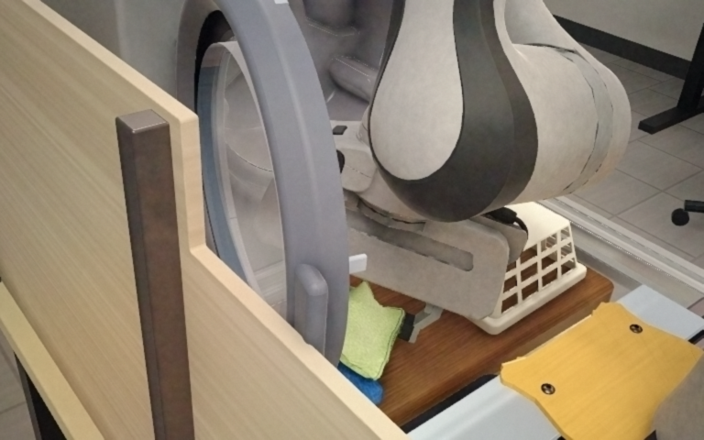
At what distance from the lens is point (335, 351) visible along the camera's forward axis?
355 mm

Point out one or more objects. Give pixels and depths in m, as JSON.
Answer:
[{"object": "white basket", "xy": [540, 219], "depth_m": 0.703}]

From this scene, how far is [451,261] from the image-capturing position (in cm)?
55.9

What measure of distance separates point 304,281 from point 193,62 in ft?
0.712

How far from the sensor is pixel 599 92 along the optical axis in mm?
428

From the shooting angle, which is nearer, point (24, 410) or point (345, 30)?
point (345, 30)

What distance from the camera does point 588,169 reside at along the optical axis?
43.7cm

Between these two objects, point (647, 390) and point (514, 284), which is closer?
point (647, 390)

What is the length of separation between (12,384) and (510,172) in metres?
1.663

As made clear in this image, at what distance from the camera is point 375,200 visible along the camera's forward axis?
0.523 m

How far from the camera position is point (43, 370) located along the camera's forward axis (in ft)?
2.511

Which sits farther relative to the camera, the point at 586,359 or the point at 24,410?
the point at 24,410

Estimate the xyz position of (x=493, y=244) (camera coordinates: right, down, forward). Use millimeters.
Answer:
(105, 18, 545)

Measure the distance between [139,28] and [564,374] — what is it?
357 millimetres

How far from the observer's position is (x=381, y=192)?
519mm

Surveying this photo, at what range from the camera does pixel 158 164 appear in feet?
1.173

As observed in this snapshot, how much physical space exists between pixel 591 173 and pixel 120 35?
0.310 meters

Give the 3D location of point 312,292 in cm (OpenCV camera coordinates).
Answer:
(-1.7, 3.1, 31.3)
